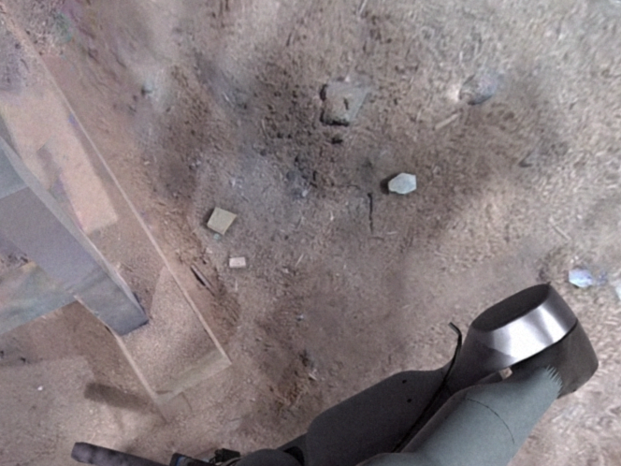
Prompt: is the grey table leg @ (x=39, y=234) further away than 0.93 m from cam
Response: yes

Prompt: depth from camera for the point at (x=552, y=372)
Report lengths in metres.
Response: 1.24 m

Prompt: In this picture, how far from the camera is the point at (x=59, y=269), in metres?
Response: 1.38 m

